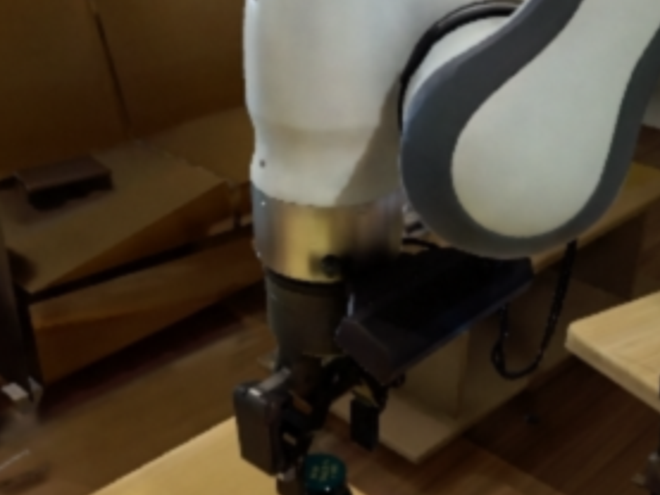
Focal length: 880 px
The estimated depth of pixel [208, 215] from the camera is two hundred twenty-eight centimetres.
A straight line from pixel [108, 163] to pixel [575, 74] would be two hundred twenty-three centimetres long.
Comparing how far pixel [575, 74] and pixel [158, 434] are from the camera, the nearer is pixel [575, 74].
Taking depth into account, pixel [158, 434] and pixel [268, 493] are one hundred thirty-five centimetres apart.
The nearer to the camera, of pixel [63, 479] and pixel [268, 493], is pixel [268, 493].
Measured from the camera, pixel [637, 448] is one hundred ninety-seven centimetres away.
